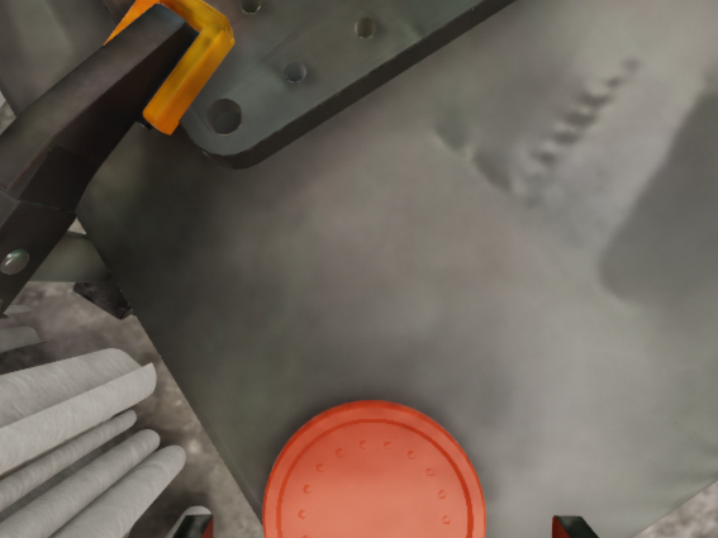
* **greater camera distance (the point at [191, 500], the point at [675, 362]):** The point at [191, 500]
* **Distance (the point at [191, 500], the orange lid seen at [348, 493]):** 97.1cm
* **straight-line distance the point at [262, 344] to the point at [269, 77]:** 8.3cm
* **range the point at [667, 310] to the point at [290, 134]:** 13.5cm
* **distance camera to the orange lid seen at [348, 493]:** 14.6cm
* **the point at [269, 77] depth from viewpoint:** 13.8cm
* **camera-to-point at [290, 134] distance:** 14.6cm
